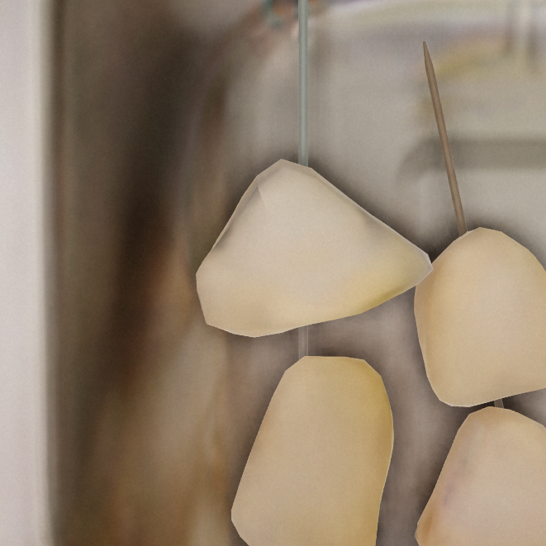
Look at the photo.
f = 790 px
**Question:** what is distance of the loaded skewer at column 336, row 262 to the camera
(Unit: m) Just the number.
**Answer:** 0.130

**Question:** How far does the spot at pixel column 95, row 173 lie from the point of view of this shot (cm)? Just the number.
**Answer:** 11.3

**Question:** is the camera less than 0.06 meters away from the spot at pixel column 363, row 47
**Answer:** no

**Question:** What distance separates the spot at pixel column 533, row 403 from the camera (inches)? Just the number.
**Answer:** 6.0

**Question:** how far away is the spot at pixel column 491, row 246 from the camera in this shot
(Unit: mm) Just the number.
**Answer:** 134

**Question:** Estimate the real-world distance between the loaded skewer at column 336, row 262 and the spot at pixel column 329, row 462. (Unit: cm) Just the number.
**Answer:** 3.4

